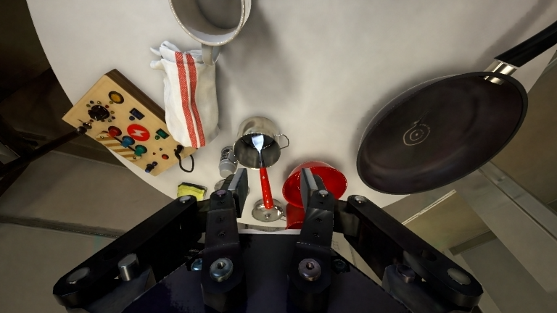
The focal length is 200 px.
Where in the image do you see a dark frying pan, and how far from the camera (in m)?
(412, 151), 0.490 m

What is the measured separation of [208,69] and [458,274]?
0.346 meters

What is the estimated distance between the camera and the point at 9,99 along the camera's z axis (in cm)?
111.0

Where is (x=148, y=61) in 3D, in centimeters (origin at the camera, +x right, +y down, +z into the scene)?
(-22.2, -16.1, 33.7)

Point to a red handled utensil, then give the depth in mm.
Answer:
(257,145), 419 mm

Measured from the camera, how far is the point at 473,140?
1.508 ft

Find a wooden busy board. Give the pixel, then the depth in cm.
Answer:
(127, 111), 36.5 cm

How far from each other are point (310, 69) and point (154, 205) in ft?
4.331

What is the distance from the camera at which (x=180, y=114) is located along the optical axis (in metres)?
0.315

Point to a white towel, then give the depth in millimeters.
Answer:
(194, 96), 319 millimeters

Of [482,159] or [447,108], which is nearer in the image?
[447,108]

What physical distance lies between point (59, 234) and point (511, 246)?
221.7cm

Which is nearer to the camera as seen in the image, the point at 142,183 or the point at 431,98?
the point at 431,98

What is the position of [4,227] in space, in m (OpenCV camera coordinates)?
(-1.260, 0.329, 0.909)

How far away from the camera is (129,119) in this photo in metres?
0.376

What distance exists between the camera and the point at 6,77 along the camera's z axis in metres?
1.033

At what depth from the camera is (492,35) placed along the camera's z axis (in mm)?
330

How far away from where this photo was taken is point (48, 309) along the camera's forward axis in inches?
31.29

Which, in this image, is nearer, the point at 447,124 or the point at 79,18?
the point at 79,18

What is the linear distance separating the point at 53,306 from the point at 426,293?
1.340 m

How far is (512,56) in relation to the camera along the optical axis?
30.1cm
